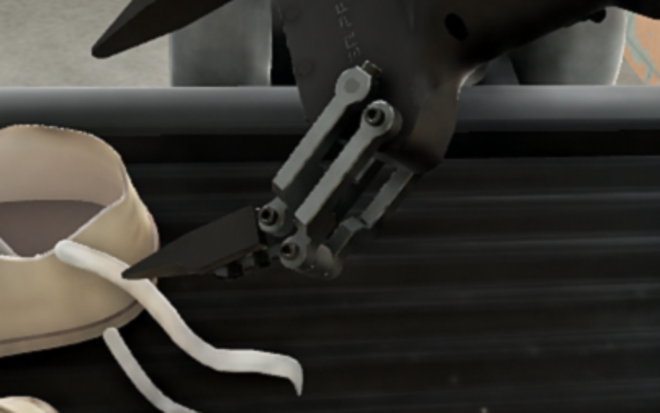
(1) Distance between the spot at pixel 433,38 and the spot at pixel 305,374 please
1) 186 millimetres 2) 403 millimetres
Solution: 1
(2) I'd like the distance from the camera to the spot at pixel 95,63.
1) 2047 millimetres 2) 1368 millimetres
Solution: 1
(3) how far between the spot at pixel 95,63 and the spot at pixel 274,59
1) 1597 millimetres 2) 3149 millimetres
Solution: 1
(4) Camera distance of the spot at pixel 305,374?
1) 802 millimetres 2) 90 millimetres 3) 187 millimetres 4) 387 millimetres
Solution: 4
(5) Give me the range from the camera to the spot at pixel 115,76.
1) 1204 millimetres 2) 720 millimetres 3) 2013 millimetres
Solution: 3
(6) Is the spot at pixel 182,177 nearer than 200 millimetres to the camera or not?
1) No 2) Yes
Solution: 1
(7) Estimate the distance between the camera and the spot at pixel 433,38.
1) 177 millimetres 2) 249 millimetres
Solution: 2
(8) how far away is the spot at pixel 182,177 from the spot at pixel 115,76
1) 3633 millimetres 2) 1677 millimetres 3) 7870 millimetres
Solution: 2
